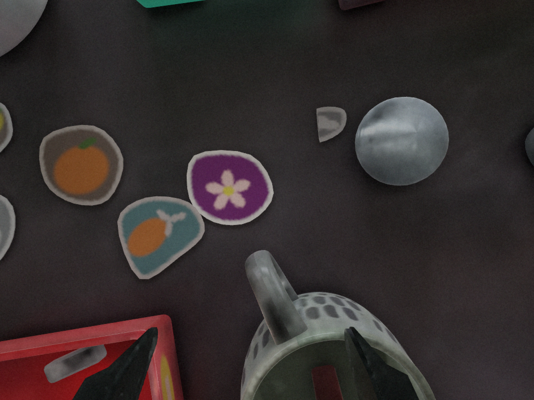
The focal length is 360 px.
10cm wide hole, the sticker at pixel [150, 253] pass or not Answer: Yes.
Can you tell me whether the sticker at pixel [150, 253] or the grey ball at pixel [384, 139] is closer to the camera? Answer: The grey ball.
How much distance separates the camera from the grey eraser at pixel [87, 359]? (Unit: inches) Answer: Around 9.7in.
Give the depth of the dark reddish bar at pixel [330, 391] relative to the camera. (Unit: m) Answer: Around 0.223m.
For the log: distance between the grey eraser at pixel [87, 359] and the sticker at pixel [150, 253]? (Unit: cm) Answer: Around 8.2cm.
